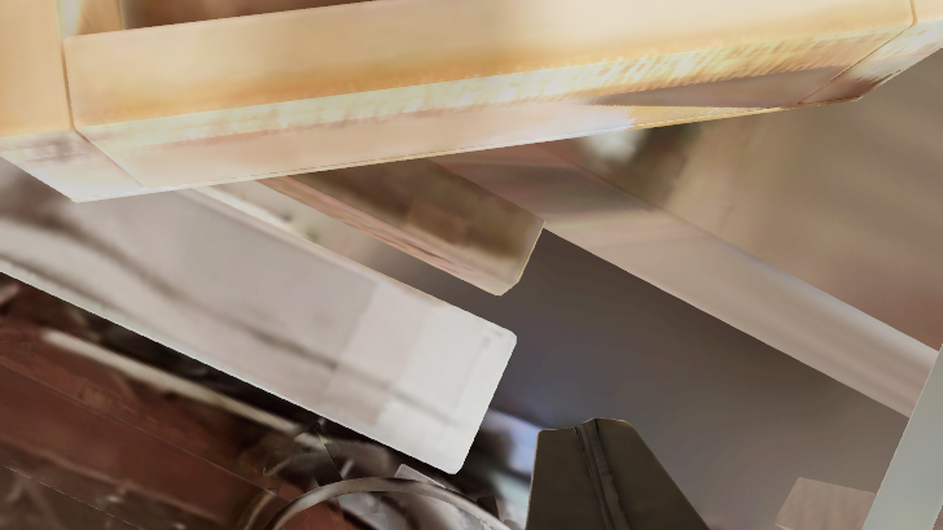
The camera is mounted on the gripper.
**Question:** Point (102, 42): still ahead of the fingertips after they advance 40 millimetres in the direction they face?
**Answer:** yes

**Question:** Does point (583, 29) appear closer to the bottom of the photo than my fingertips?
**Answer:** no

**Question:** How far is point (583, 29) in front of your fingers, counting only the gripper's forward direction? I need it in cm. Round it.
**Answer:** around 7 centimetres

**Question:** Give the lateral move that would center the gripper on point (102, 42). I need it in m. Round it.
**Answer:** left by 0.06 metres

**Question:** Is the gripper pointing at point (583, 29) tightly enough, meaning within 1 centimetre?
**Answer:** no

